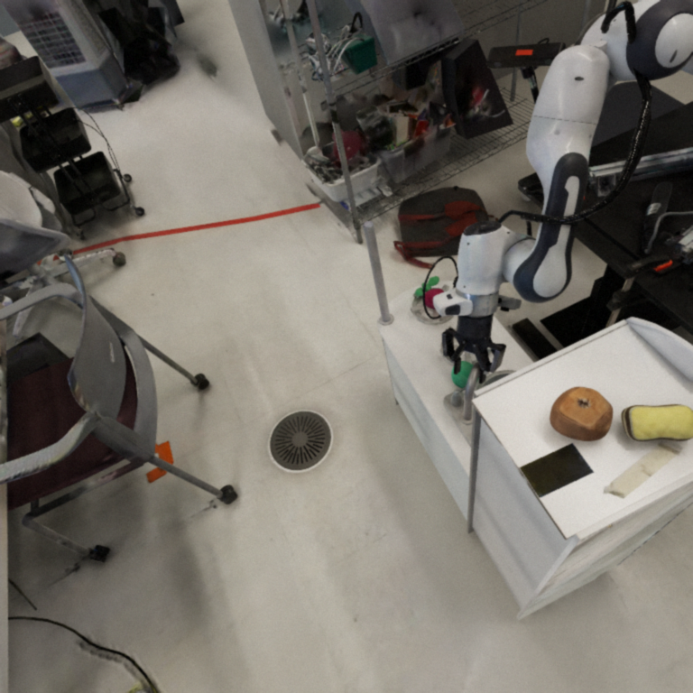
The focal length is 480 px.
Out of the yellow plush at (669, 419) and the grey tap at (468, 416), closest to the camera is the yellow plush.
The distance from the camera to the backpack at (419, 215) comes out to 2156 millimeters.
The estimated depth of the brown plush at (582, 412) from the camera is 664 millimeters.
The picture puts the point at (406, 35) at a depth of 1712 millimeters.
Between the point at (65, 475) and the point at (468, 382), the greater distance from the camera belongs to the point at (65, 475).
